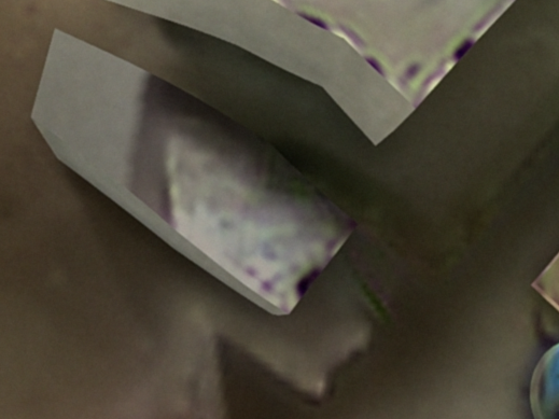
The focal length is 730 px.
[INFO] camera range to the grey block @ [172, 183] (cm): 22.6
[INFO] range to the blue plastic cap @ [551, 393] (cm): 26.7
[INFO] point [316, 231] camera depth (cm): 23.1
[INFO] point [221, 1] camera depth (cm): 23.4
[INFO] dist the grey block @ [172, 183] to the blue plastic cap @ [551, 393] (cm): 15.9
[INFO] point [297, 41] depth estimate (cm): 23.1
